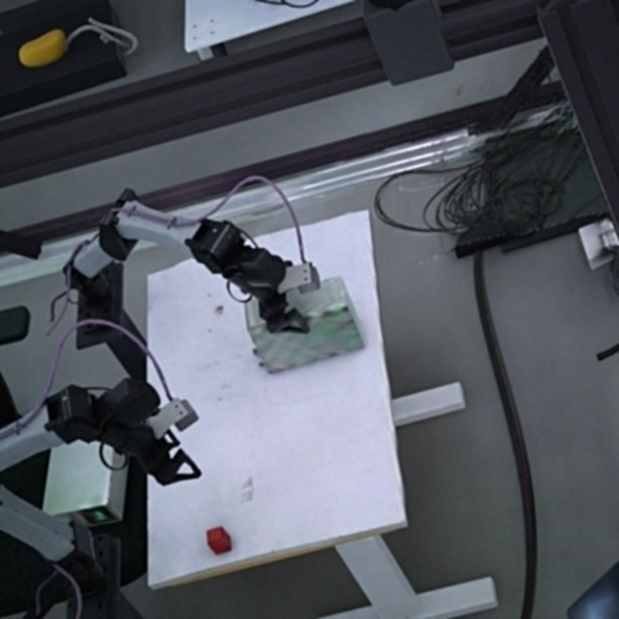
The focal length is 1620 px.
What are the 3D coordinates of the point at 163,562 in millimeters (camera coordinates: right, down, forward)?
(-273, 473, 3026)

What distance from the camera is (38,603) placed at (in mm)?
3004

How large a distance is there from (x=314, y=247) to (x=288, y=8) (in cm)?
145.6

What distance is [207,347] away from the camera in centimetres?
331.7

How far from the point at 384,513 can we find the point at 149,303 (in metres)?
0.82

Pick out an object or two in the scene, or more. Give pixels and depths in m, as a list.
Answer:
- red building block [219, 535]: 2.957 m

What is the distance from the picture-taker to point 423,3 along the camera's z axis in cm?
117.5

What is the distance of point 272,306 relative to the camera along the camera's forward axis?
9.987ft

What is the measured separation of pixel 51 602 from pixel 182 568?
1.346 feet

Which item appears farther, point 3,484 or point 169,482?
point 3,484

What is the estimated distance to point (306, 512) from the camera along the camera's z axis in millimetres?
2979

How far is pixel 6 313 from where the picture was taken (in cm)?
340.0

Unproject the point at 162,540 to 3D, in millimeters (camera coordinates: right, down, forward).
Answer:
(-278, 437, 3058)

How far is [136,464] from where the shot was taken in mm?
3354

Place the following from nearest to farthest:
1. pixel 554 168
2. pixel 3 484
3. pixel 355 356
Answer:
pixel 355 356 → pixel 3 484 → pixel 554 168

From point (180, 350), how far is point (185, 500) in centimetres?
37.3

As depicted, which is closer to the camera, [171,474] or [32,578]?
[171,474]

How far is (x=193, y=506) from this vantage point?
10.099 ft
